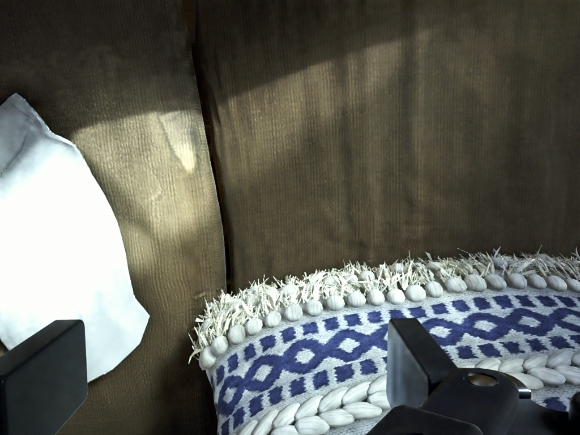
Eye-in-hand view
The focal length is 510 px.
> Tell me how to nudge the arm so it's aiming right at the spot at column 281, row 387. Reply in plain English.
In its own frame, the gripper should go toward the spot at column 281, row 387 by 0.01 m to the right and 0.16 m down.
> Horizontal alignment with the spot at column 296, row 395 requires moving which way, left or right? Reply in plain English.
The lateral correction needed for the spot at column 296, row 395 is to the right.
> Is the spot at column 289, row 433 at a distance of less than 0.5 m from the tips of the gripper fingers?
Yes.
> How much approach distance remains between the fingertips and the spot at column 296, row 395? Reply in plain English.
The spot at column 296, row 395 lies ahead of the gripper tips, along the gripper axis, by 0.29 m.
> How far must the jaws travel forward to reach the level of the spot at column 281, row 387? Reply in plain English.
Ignoring sideways offset, the spot at column 281, row 387 is ahead of the fingertips along the approach axis by 0.30 m.
> Should the arm shift up or down, in the image from its camera, to be aimed at the spot at column 296, row 395? Reply in plain English.
Aiming the end effector at the spot at column 296, row 395 requires, in the camera image, a move down.
